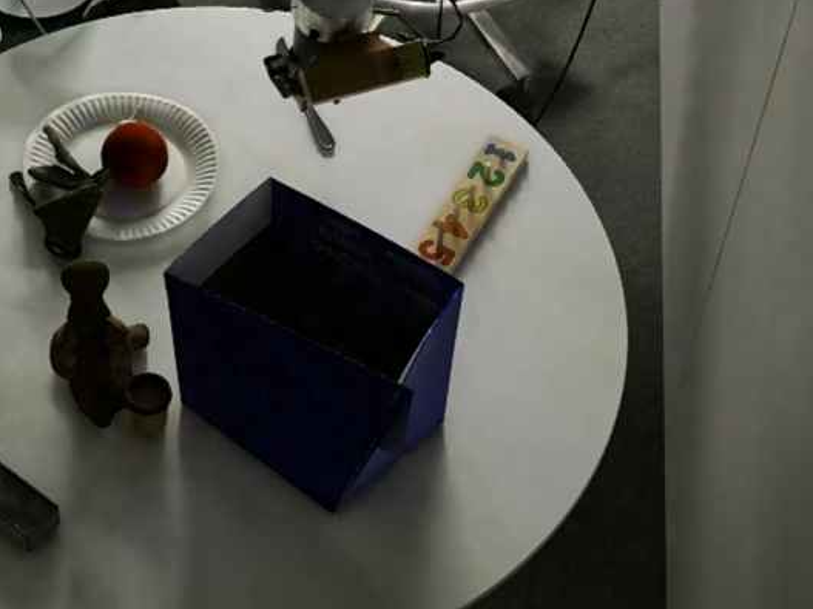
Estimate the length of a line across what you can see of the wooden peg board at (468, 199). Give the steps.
True size ≈ 5.2 cm
Edge pixels: (453, 189), (490, 214)
Apparent size = √((490 − 453)² + (214 − 189)²) = 45 px
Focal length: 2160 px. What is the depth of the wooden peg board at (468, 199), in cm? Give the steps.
Depth = focal length × true size / apparent size = 2160 × 5.2 / 45 = 249.6 cm
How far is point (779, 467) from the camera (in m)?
2.599
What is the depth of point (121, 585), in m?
2.167
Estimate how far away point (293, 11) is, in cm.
230.3
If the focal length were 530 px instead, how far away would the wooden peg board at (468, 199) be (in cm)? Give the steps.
Depth = focal length × true size / apparent size = 530 × 5.2 / 45 = 61.2 cm
